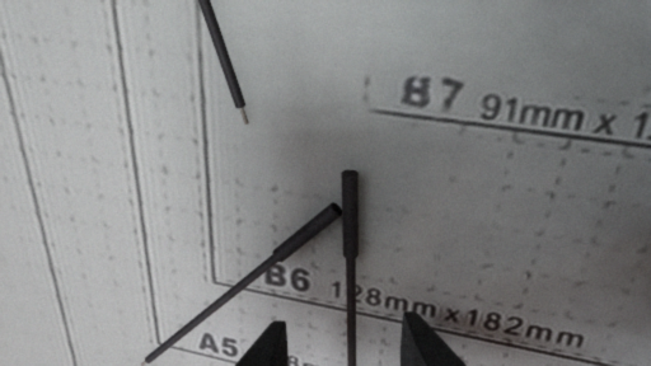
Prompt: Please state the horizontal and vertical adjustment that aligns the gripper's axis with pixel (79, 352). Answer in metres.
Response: The in-plane displacement from the gripper axis to pixel (79, 352) amounts to 0.09 m left and 0.04 m down.

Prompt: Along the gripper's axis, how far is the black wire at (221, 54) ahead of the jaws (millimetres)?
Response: About 19 mm along the axis.

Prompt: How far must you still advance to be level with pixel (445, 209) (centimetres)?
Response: About 1 cm along the axis.

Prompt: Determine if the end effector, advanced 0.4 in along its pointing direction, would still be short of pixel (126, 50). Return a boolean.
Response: True

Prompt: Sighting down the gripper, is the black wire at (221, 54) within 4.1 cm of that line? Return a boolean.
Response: False

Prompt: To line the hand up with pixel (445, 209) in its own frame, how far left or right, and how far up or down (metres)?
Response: It's 0.02 m right and 0.03 m up in the gripper's frame.

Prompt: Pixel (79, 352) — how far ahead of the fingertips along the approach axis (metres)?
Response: Around 0.03 m forward.

